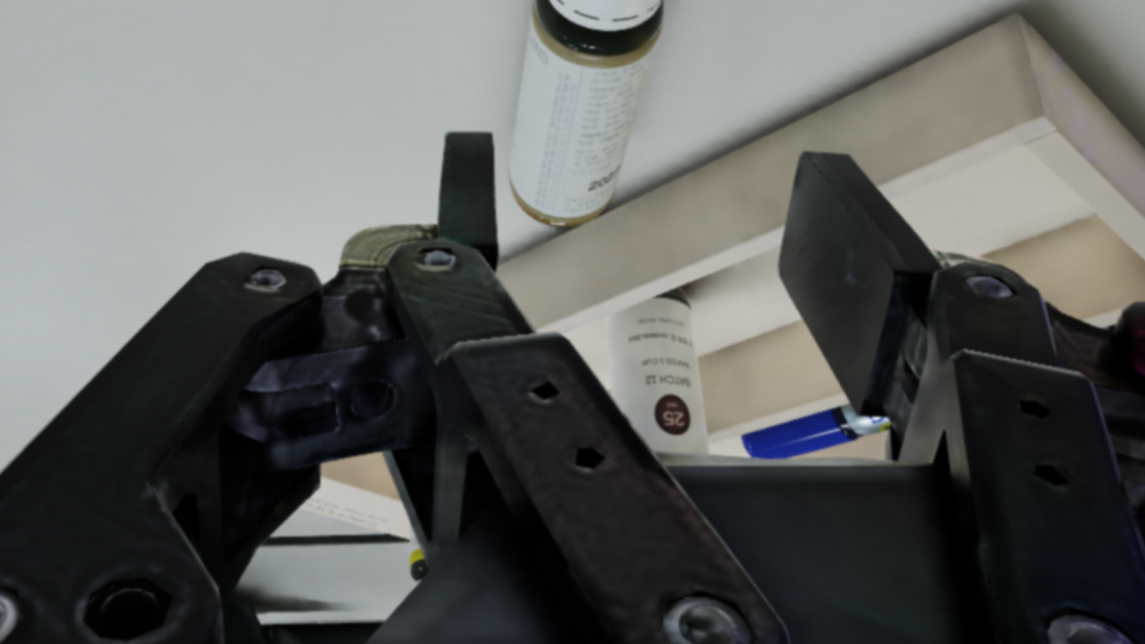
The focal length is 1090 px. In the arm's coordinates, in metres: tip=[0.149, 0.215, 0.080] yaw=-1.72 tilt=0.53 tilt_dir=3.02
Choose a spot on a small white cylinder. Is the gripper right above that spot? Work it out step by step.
Small white cylinder: pixel (588, 106)
Going straight down, the gripper lands at: (618, 27)
Offset right in the image ≈ -0.003 m
Offset up in the image ≈ -0.021 m
Image right, in the arm's axes = (cos(yaw), sin(yaw)) = (cos(-1.72), sin(-1.72)) = (-0.149, -0.989)
Image up, in the arm's axes = (-sin(yaw), cos(yaw)) = (0.989, -0.149)
Move = offset right × image right + offset up × image up = -0.003 × (-0.149, -0.989) + (-0.021) × (0.989, -0.149) = (-0.020, 0.006) m
Goal = tip + move = (0.149, 0.215) + (-0.020, 0.006) = (0.129, 0.221) m
Distance to move = √((-0.020)² + 0.006²) = 0.021 m
Lined up (within 0.02 m)? 0.021 ≥ 0.02, so no
